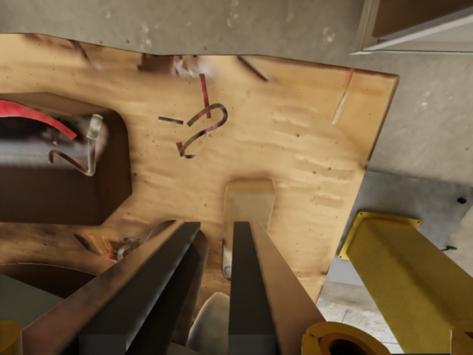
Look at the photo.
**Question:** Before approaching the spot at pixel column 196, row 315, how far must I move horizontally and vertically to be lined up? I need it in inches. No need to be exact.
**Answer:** left 1 and down 5

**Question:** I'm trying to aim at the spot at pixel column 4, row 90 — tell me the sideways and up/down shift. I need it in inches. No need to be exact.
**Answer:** left 6 and up 3

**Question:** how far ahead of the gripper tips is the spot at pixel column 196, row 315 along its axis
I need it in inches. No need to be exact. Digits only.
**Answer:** 5

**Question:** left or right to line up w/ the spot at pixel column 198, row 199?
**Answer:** left

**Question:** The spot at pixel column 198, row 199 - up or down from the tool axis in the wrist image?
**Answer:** up

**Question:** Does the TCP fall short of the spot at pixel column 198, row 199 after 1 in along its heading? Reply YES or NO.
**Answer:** YES

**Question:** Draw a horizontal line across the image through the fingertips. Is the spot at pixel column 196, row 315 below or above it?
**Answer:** below

